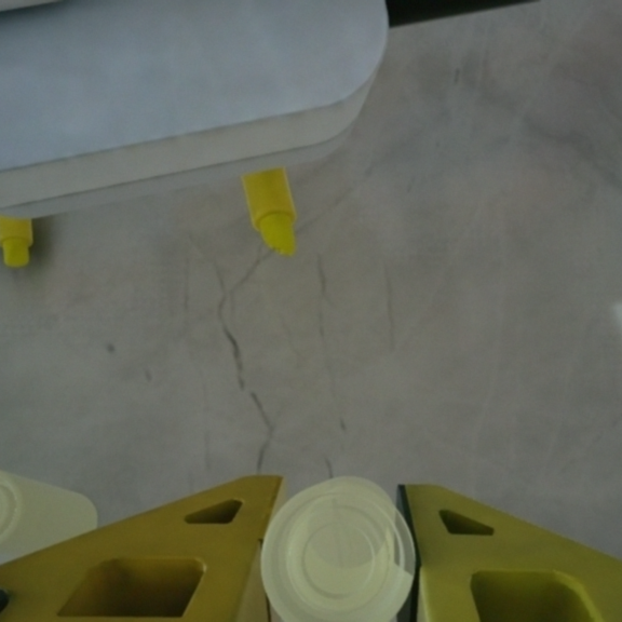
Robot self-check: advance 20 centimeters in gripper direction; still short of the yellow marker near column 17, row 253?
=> no
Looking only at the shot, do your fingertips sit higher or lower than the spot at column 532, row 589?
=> higher
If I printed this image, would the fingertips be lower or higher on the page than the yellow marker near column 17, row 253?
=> lower
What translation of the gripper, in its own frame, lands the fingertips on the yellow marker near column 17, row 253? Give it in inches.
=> left by 3.3 inches / down by 0.5 inches / forward by 3.7 inches
